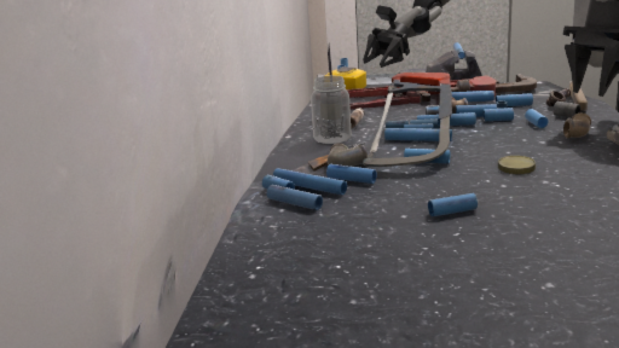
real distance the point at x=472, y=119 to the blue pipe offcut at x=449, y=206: 14.6 inches
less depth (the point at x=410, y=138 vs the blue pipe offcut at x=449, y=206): the blue pipe offcut at x=449, y=206
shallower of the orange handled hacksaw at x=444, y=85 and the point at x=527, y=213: the point at x=527, y=213
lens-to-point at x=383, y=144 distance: 44.9 inches
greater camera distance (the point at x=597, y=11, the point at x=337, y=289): the point at x=597, y=11
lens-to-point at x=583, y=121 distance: 43.1 inches
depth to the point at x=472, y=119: 46.8 inches
